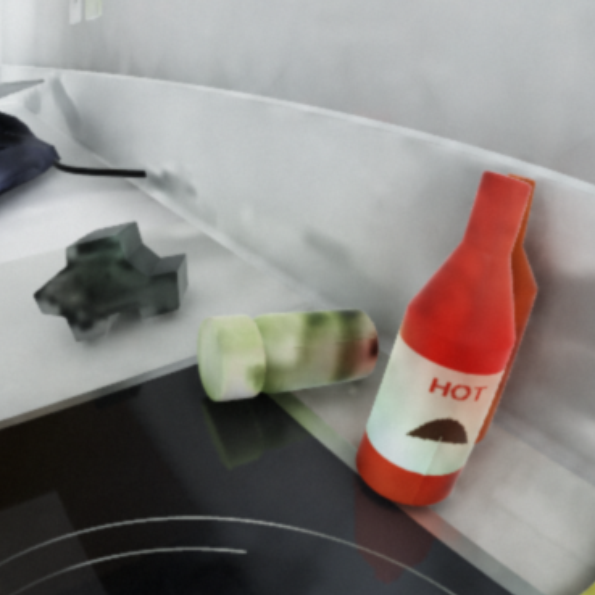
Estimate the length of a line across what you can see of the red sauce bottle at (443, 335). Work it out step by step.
Physical size ~ 3.3 cm
Edge pixels: (401, 321), (509, 358)
Size in pixels = sqrt((509 - 401)**2 + (358 - 321)**2) = 114 px
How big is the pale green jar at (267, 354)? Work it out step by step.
Physical size ~ 7.1 cm
Edge pixels: (198, 359), (378, 348)
Size in pixels = sqrt((378 - 198)**2 + (359 - 348)**2) = 180 px
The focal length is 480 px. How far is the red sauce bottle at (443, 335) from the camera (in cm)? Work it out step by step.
Depth = focal length * physical size / size in pixels = 480 * 3.3 / 114 = 13.9 cm
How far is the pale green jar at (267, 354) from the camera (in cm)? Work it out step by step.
Depth = focal length * physical size / size in pixels = 480 * 7.1 / 180 = 18.9 cm
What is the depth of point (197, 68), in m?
0.350
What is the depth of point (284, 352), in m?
0.171
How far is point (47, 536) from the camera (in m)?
0.114
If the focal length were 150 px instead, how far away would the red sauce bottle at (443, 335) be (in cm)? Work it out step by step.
Depth = focal length * physical size / size in pixels = 150 * 3.3 / 114 = 4.3 cm
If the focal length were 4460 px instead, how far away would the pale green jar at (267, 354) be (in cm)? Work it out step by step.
Depth = focal length * physical size / size in pixels = 4460 * 7.1 / 180 = 175.9 cm
